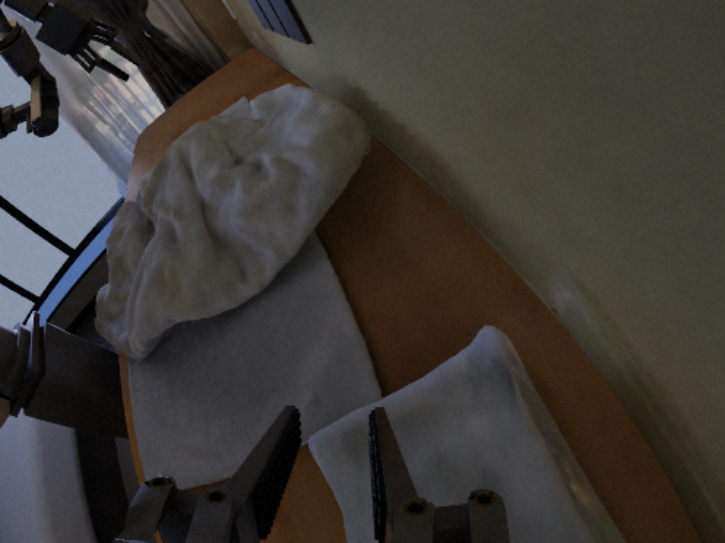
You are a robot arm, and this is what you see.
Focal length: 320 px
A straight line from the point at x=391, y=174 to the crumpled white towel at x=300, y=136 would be 0.13 meters long.
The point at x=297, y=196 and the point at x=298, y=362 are 0.17 meters apart.
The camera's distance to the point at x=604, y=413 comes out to 0.21 meters.
